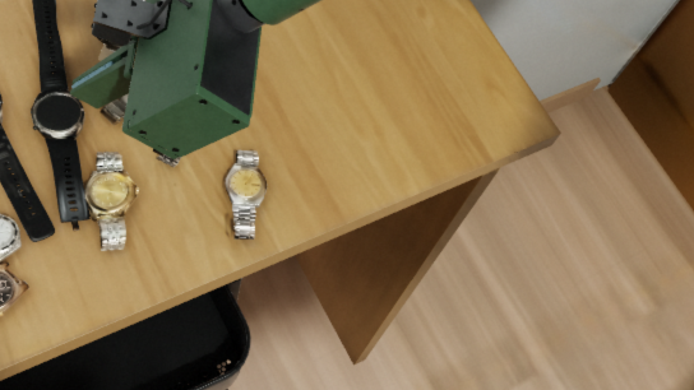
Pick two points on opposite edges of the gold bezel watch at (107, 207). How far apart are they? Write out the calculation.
Physical size: about 7.7 cm
Edges: (99, 236), (122, 155)
Apparent size = sqrt((122 - 99)^2 + (236 - 155)^2) = 84 px
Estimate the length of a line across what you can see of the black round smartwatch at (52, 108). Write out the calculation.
Physical size: about 4.5 cm
Edges: (30, 112), (81, 104)
Apparent size = sqrt((81 - 30)^2 + (112 - 104)^2) = 52 px
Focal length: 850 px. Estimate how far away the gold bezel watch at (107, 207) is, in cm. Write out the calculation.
Depth = focal length * physical size / apparent size = 850 * 7.7 / 84 = 77.9 cm
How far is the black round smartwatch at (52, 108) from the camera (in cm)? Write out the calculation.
Depth = focal length * physical size / apparent size = 850 * 4.5 / 52 = 73.6 cm
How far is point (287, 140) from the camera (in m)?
0.811
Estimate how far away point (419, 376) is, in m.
1.619
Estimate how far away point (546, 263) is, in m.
1.764
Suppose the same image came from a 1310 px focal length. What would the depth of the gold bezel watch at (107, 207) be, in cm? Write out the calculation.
Depth = focal length * physical size / apparent size = 1310 * 7.7 / 84 = 120.1 cm
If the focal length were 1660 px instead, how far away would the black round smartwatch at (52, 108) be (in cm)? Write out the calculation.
Depth = focal length * physical size / apparent size = 1660 * 4.5 / 52 = 143.7 cm
